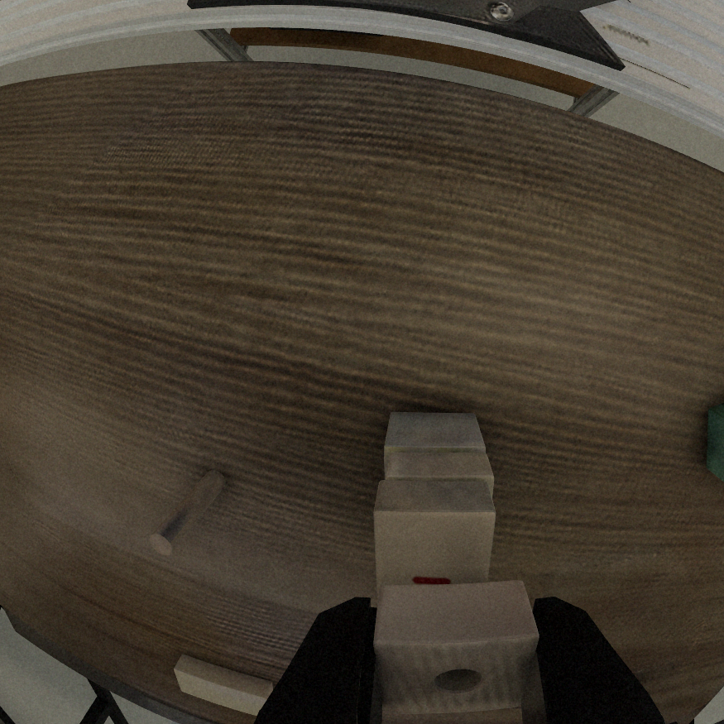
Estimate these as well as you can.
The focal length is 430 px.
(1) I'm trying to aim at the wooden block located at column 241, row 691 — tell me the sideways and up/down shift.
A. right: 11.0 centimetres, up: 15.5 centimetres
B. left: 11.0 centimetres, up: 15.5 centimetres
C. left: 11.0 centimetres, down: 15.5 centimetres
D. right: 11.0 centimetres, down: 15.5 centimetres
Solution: C.
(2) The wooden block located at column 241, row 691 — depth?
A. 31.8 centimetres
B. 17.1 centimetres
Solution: B.
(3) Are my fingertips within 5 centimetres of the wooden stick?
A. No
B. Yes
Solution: A.
